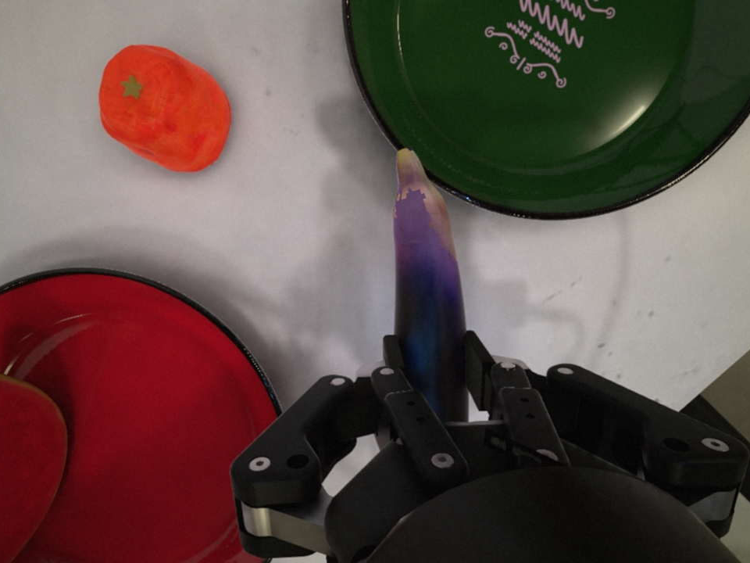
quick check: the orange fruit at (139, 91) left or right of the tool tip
Left for the orange fruit at (139, 91).
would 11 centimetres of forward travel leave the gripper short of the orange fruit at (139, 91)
No.
